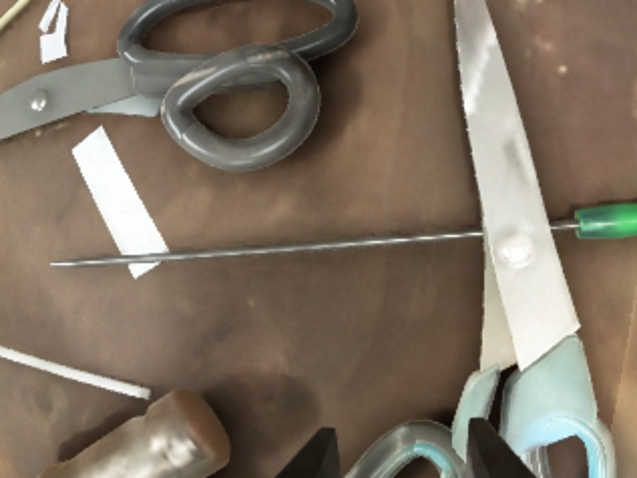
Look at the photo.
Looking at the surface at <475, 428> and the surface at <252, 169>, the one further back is the surface at <252, 169>.
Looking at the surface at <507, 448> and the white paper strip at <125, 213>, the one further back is the white paper strip at <125, 213>.
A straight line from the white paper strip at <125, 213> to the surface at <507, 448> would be 15.7cm long.
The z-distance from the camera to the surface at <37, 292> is 19.7cm.
